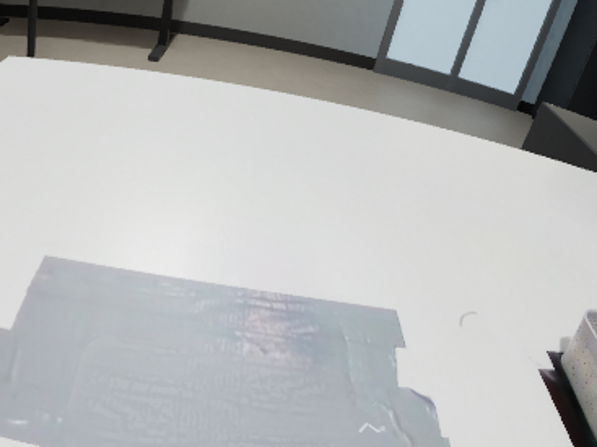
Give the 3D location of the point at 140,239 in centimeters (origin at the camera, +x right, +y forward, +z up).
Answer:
(-14.8, 48.7, -1.4)

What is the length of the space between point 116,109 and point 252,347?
0.451 metres

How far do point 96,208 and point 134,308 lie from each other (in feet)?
0.480

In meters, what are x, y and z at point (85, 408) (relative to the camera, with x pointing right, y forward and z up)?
(-0.145, 0.325, -0.121)

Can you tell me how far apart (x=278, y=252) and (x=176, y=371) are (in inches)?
7.09

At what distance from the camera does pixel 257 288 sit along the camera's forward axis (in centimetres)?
46.7

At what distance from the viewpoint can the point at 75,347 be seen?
366 mm

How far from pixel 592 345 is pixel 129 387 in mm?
391

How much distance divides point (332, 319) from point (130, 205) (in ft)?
0.776

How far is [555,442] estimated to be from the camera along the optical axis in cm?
38.2

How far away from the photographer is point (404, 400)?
0.393 meters

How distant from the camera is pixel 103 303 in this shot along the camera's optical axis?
410 millimetres

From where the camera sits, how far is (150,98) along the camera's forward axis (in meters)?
0.762

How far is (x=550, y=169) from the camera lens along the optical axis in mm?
917

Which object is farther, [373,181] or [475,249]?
[373,181]

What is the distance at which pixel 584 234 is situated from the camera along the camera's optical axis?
28.54 inches

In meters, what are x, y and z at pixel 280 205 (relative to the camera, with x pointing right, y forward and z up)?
(-0.020, 0.589, 0.020)

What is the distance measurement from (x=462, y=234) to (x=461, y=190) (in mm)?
123

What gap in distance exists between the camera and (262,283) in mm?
474
